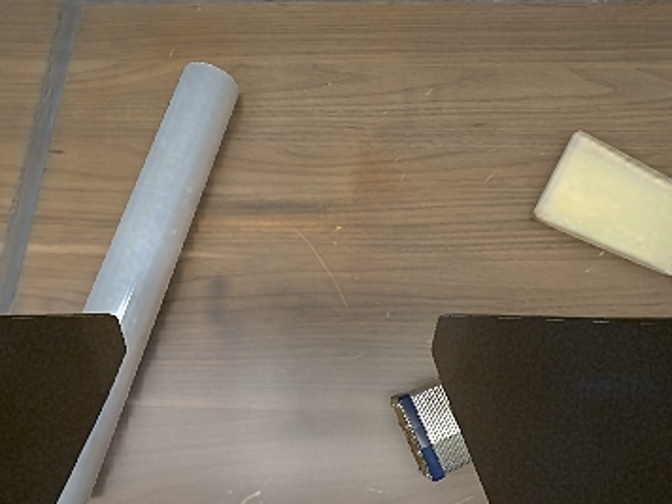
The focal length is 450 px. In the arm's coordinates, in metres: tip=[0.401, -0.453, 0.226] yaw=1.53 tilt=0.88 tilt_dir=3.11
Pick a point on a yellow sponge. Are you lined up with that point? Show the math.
Yellow sponge: pixel (627, 204)
Spot straight below the gripper: (295, 363)
Gap right in the image ≈ 0.246 m
Gap up in the image ≈ 0.112 m
Image right, in the arm's axes = (cos(yaw), sin(yaw)) = (cos(1.53), sin(1.53)) = (0.041, 0.999)
Image up, in the arm's axes = (-sin(yaw), cos(yaw)) = (-0.999, 0.041)
Move = gap right × image right + gap up × image up = 0.246 × (0.041, 0.999) + 0.112 × (-0.999, 0.041) = (-0.102, 0.250) m
Goal = tip + move = (0.401, -0.453) + (-0.102, 0.250) = (0.299, -0.203) m
Distance to move = √((-0.102)² + 0.250²) = 0.270 m
Lined up (within 0.02 m)? 0.270 ≥ 0.02, so no
